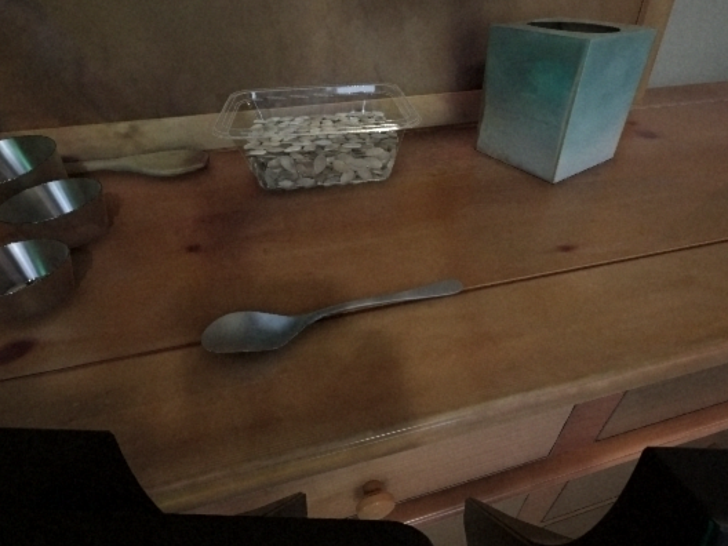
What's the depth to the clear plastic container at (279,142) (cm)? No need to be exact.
About 35 cm
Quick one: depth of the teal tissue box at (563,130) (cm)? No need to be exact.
About 34 cm
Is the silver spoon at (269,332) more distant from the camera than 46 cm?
No
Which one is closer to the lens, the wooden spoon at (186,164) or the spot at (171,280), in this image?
The spot at (171,280)
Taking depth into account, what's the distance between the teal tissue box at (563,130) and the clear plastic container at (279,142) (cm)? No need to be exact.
About 27 cm
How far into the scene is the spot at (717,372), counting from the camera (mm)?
About 396 mm
